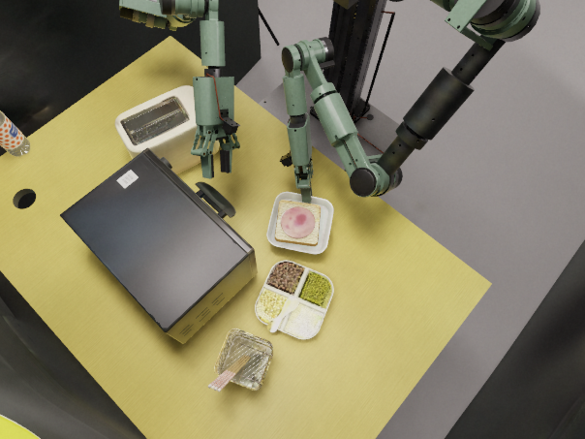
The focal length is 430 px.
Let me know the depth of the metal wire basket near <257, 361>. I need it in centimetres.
Around 97.6 cm
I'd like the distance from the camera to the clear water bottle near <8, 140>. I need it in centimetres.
Around 109.7 cm
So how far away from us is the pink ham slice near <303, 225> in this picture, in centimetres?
Around 106.2 cm
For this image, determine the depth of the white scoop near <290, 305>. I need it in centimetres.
Around 101.6 cm
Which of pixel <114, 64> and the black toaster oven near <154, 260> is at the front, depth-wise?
The black toaster oven near <154, 260>
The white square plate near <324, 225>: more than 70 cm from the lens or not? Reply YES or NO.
YES
